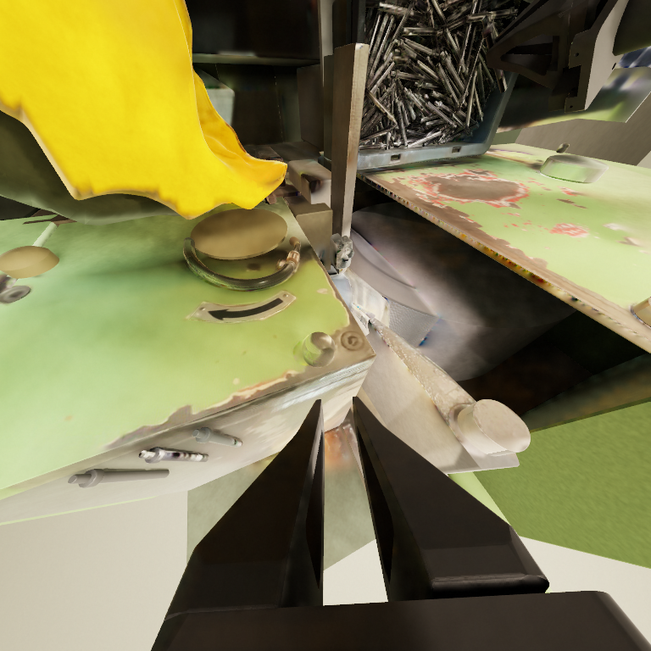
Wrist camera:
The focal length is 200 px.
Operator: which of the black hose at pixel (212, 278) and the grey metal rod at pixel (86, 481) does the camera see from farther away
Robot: The black hose.
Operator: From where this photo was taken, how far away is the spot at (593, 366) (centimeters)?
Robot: 40.3 cm.
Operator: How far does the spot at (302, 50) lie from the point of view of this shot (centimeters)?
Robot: 30.3 cm.
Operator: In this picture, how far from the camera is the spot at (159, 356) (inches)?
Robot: 5.1 in.
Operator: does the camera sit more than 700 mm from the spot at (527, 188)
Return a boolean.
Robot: False
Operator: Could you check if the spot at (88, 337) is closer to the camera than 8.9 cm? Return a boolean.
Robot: False
